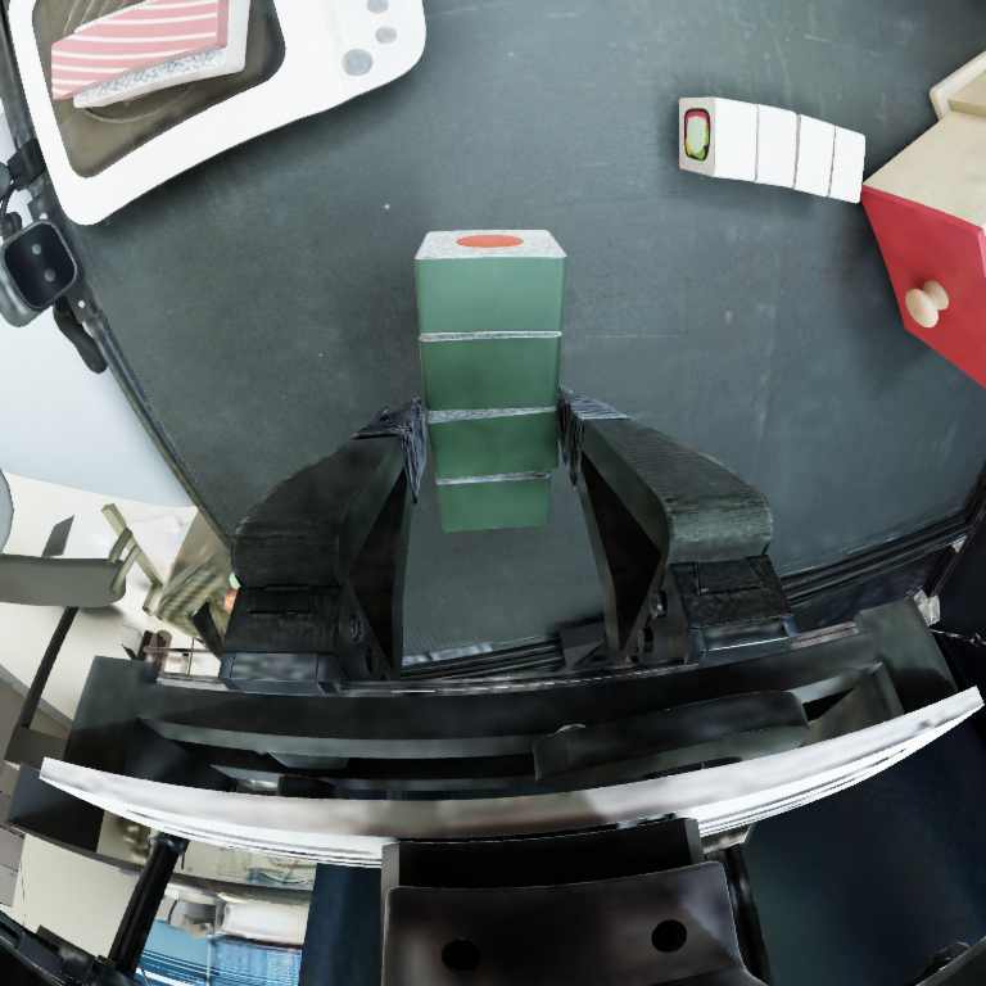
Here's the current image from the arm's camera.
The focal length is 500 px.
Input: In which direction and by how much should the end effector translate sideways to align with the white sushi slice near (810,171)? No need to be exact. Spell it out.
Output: Right: fifteen centimetres
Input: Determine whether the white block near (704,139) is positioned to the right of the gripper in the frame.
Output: Yes
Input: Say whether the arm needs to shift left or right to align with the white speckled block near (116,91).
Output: Left
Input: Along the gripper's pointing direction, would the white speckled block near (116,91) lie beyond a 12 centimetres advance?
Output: No
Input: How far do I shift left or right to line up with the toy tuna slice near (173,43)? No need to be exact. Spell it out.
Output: Left: ten centimetres
